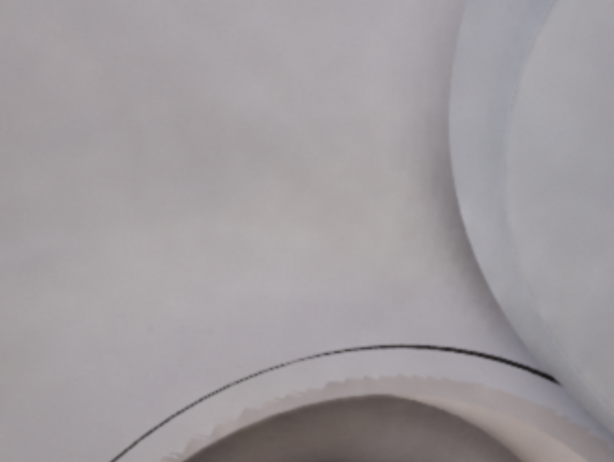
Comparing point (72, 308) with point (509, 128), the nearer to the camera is point (509, 128).
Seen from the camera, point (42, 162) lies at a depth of 0.102 m.
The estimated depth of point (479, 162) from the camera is 0.087 m.
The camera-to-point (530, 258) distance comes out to 0.088 m.
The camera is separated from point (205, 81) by 0.106 m.
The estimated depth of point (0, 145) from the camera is 0.102 m.
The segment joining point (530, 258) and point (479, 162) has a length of 0.013 m.
